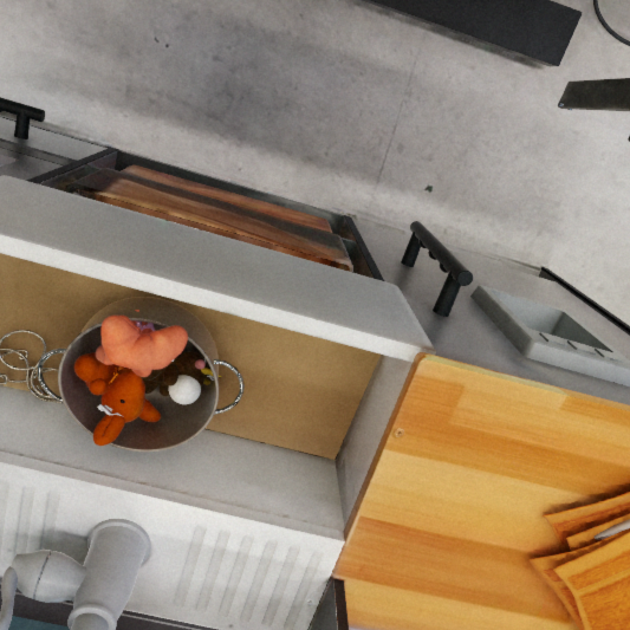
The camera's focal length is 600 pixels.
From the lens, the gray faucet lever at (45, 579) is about 14.8 inches away.
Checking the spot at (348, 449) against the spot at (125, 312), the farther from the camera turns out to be the spot at (348, 449).
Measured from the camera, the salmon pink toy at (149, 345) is 15.3 inches away.
